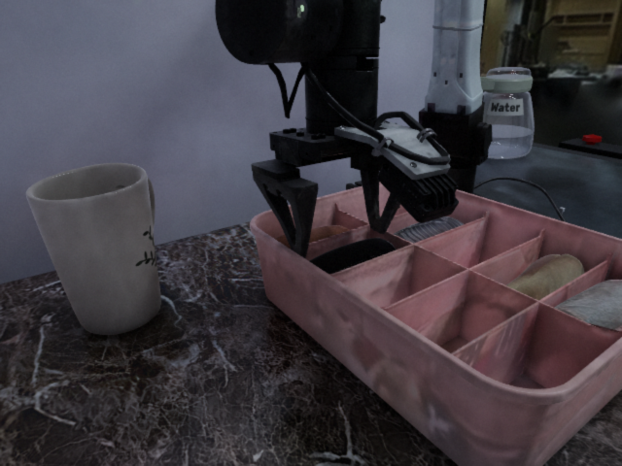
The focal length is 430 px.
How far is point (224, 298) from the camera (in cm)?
45.1
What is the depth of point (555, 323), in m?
0.305
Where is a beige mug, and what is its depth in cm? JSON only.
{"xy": [98, 272], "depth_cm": 36.0}
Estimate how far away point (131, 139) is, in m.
0.581
